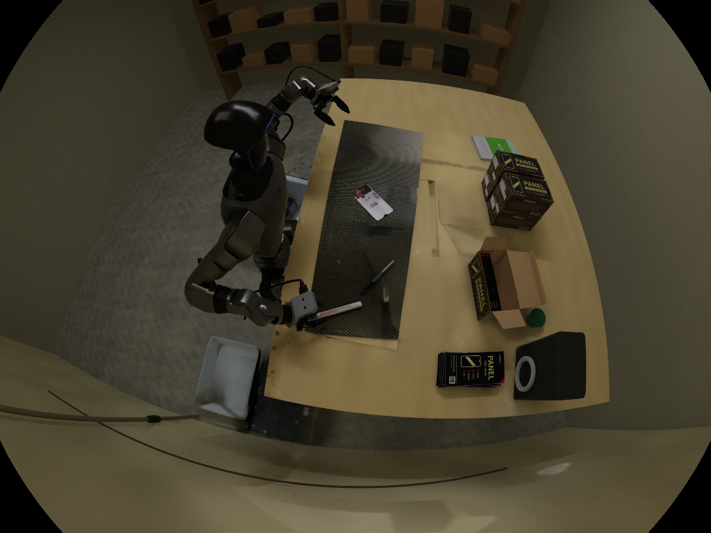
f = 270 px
Query: Compute the depth of point (264, 144) in camera coordinates.
1: 218.8 cm 2: 50.8 cm 3: 105.4 cm 4: 24.5 cm
Result: 2: 50.8 cm
Query: Compute the depth of the open carton box at (508, 268) in camera coordinates.
1: 69.0 cm 2: 36.1 cm 3: 18.9 cm 4: 9.9 cm
Result: 1: 69.0 cm
Query: Compute the depth of the black speaker at (555, 362) in camera coordinates.
1: 24.8 cm 2: 46.9 cm 3: 13.1 cm
Result: 2: 46.9 cm
Query: Compute the depth of the black packet at (480, 365) in camera coordinates.
1: 28.4 cm 2: 62.5 cm
Result: 2: 62.5 cm
